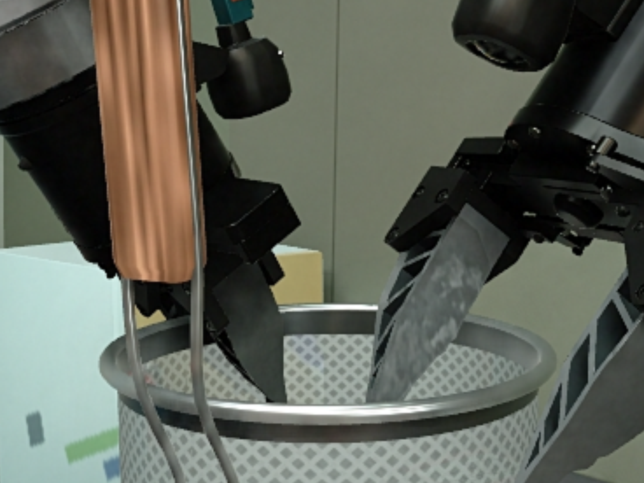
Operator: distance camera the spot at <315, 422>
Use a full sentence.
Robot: The picture puts the spot at <315, 422> at a depth of 33.1 centimeters.
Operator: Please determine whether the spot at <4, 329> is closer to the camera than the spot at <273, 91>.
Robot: No
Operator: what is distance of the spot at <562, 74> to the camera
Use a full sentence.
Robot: In this image, the depth of the spot at <562, 74> is roughly 34.8 centimeters.
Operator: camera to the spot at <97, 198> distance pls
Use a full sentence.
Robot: The spot at <97, 198> appears at a camera distance of 40.7 centimeters.
